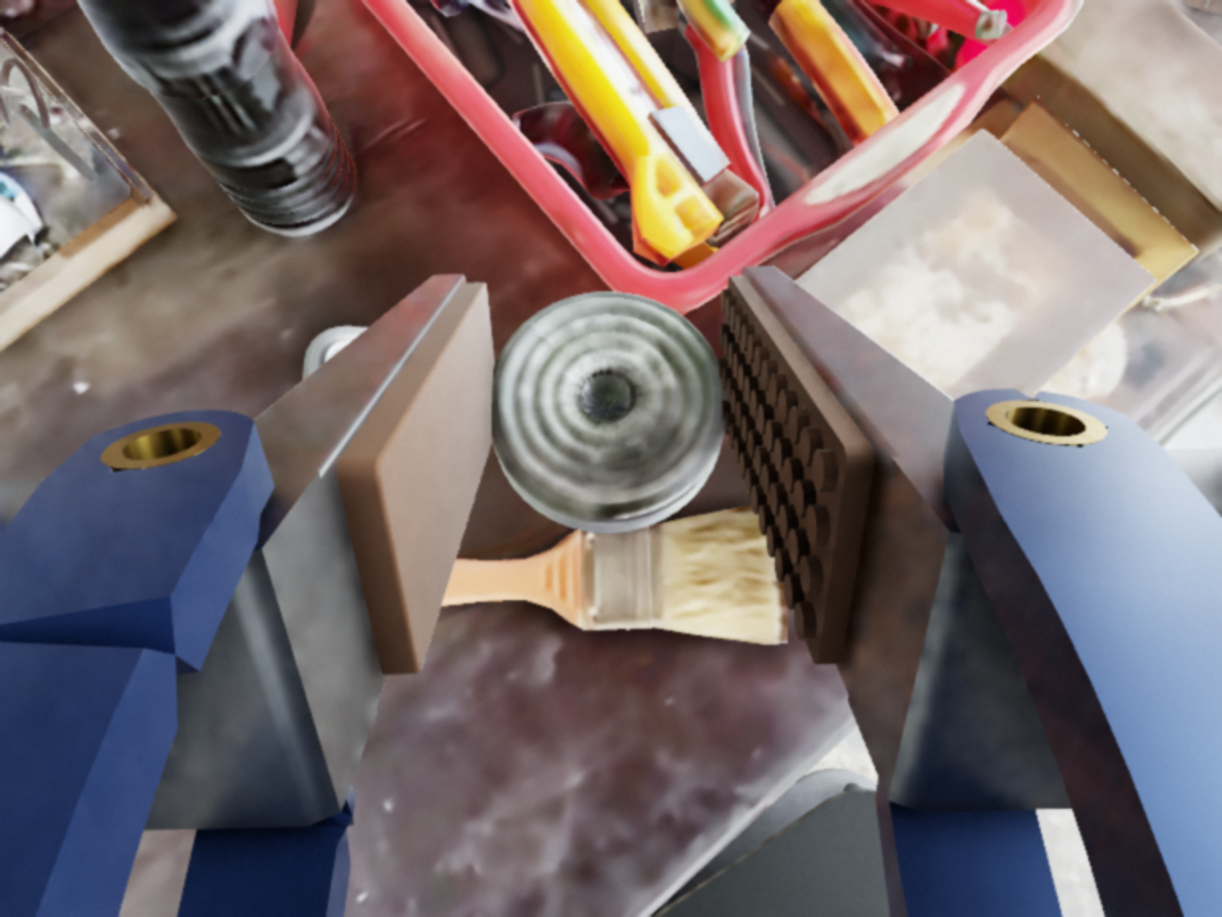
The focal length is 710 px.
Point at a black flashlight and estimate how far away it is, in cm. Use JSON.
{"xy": [244, 66], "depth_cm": 22.9}
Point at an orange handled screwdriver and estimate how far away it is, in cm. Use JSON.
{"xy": [813, 27], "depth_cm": 27.8}
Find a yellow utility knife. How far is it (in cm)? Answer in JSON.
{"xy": [595, 32], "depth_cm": 25.8}
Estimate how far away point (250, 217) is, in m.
0.309
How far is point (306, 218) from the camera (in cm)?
30.4
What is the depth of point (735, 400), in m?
0.088
